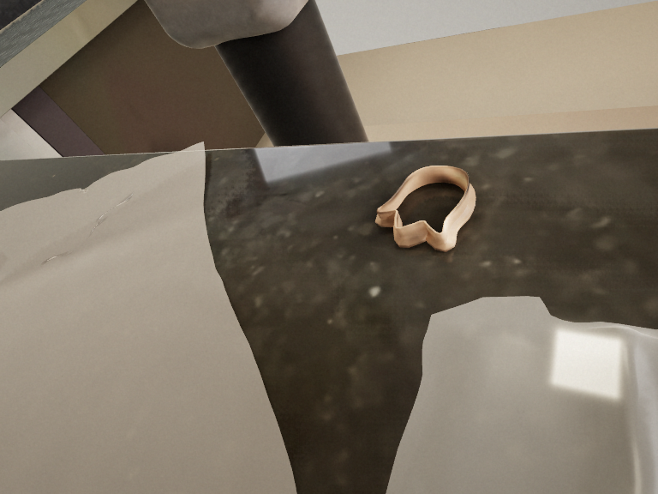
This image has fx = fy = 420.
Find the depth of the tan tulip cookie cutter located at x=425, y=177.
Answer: about 0.24 m
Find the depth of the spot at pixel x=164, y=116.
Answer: about 1.50 m
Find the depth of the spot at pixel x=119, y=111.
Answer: about 1.36 m
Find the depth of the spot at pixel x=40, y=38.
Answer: about 1.11 m
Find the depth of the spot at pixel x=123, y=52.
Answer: about 1.35 m
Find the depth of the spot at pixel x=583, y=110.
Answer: about 1.43 m
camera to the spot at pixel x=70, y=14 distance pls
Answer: about 1.17 m
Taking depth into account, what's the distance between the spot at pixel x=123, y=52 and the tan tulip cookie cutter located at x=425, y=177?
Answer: about 1.44 m
